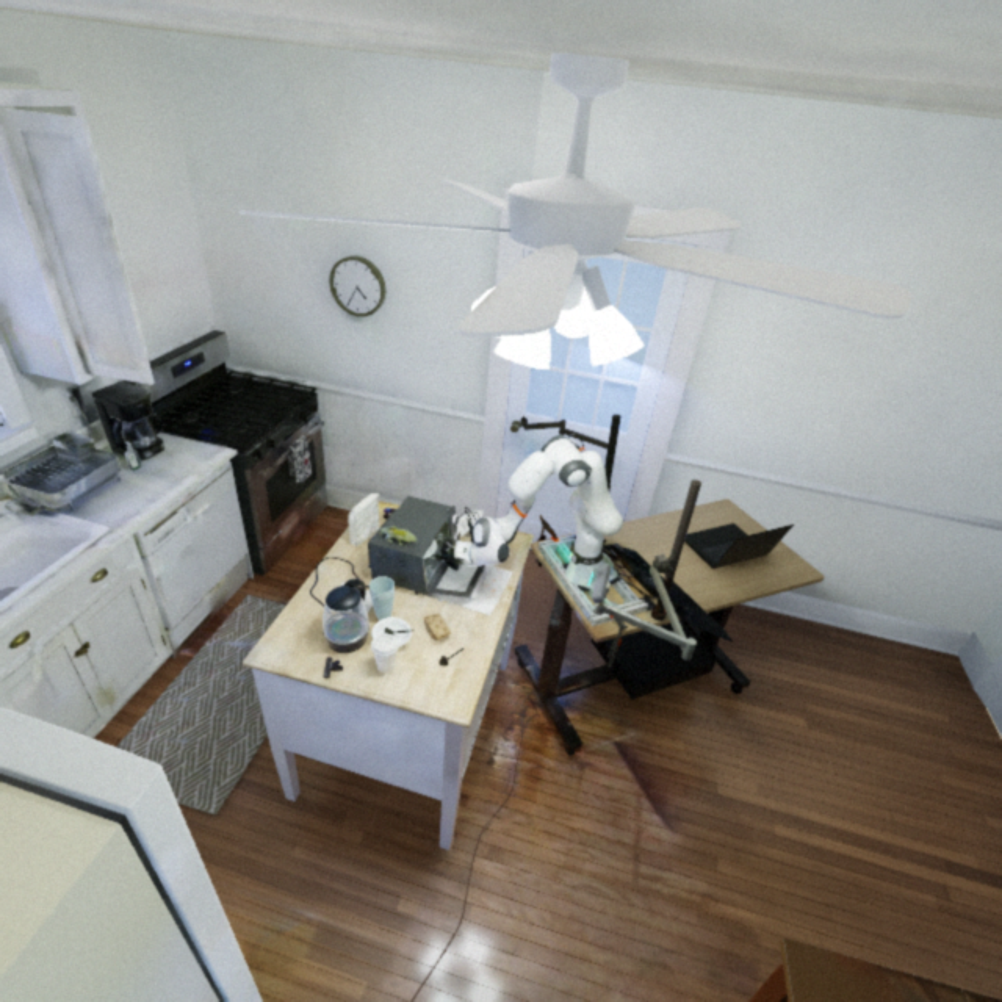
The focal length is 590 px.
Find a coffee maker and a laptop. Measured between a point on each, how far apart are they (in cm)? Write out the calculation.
Coffee maker: pixel (135, 398), depth ≈ 276.0 cm
Laptop: pixel (728, 537), depth ≈ 286.9 cm
Gap in the image plane ≈ 287.2 cm
Depth gap = 286.9 − 276.0 = 10.9 cm
Distance = √(gap in the image plane² + depth gap²) = √(287.2² + 10.9²) = 287.4 cm
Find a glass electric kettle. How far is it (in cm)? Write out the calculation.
Position in the image: (342, 625)
Edge pixels: (346, 582), (346, 650)
Apparent span = 650 − 582 = 68 px
Actual span ≈ 23.6 cm
Distance from the camera = focal length × actual span ÷ apparent span = 590 × 23.6 ÷ 68 = 204.8 cm
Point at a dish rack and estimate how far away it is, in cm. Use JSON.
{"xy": [33, 484], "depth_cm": 258.1}
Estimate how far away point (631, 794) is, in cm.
268.5
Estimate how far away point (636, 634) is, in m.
3.14
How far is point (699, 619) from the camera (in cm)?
233.9
